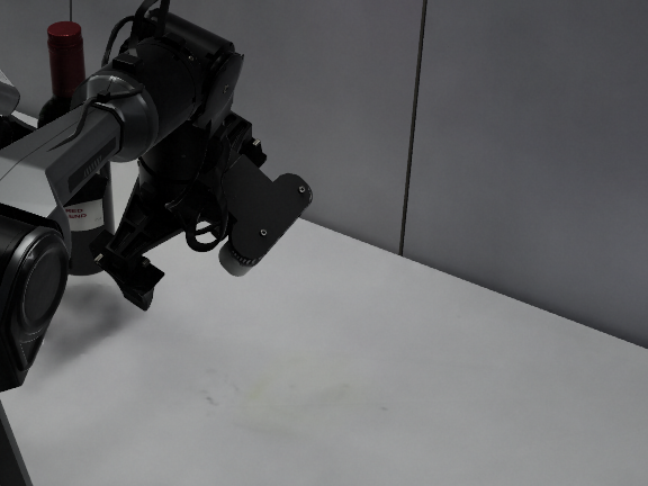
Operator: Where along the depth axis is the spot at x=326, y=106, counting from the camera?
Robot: 1.88m.
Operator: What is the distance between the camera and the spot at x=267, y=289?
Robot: 1.85m.
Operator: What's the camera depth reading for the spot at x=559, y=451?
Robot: 1.66m.
